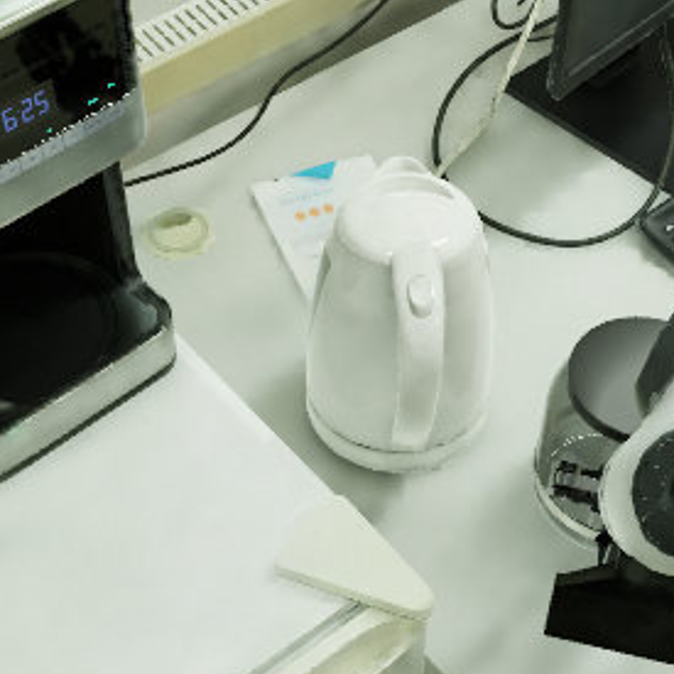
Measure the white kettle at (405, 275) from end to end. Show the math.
Actual size ≈ 23.9 cm
Edge pixels: (392, 450), (414, 159)
Apparent size = √((414 − 392)² + (450 − 159)²) = 292 px
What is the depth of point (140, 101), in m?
0.867
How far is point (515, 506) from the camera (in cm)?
114.1
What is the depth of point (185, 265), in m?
1.316
